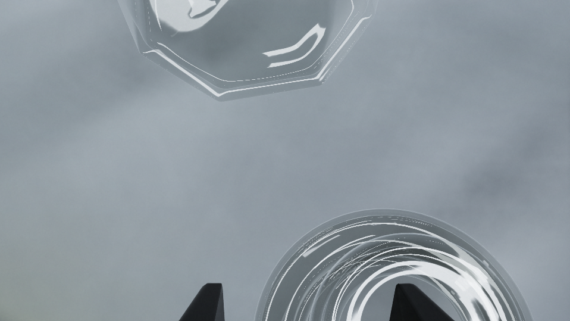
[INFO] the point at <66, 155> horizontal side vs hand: left
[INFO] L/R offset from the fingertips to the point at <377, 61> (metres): right 0.045
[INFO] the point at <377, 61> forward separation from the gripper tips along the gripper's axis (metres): 0.165
